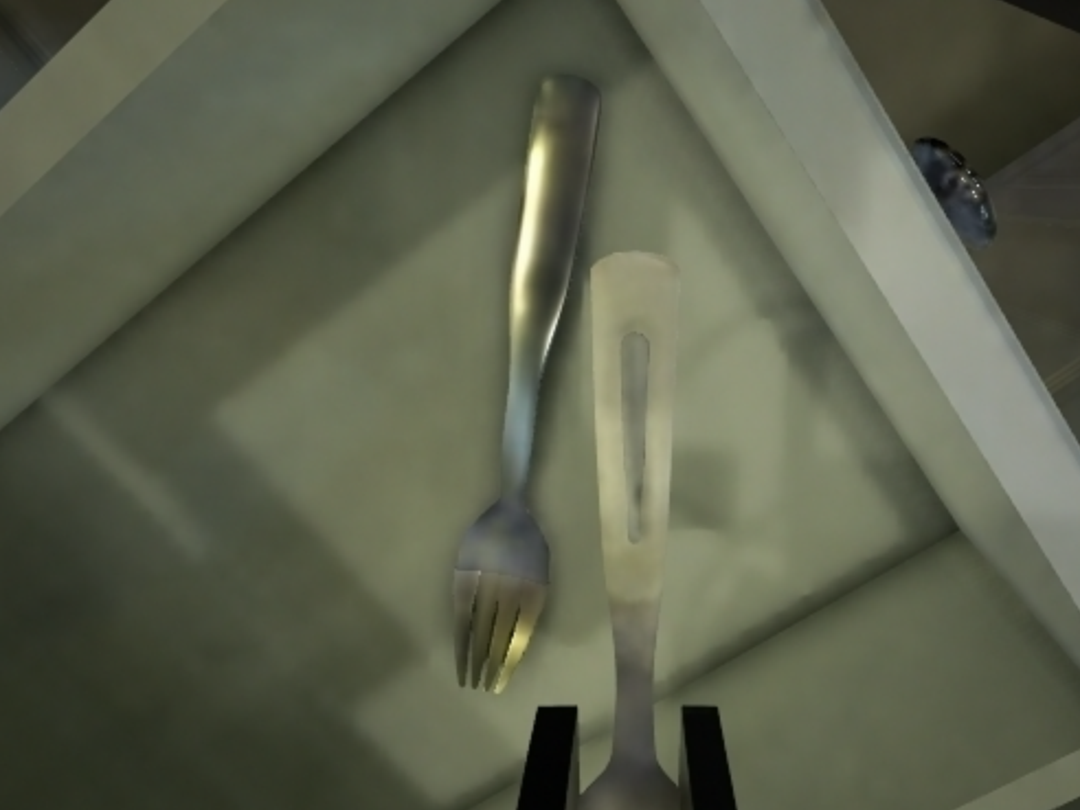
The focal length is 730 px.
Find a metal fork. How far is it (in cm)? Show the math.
Position in the image: (490, 545)
Endpoints: (488, 691), (556, 74)
Apparent size = sqrt((556 - 488)^2 + (691 - 74)^2) = 621 px
True size: about 20.2 cm
Depth = focal length * true size / apparent size = 730 * 20.2 / 621 = 23.7 cm
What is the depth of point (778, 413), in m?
0.240
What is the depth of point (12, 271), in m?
0.157
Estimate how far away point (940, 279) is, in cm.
10.7
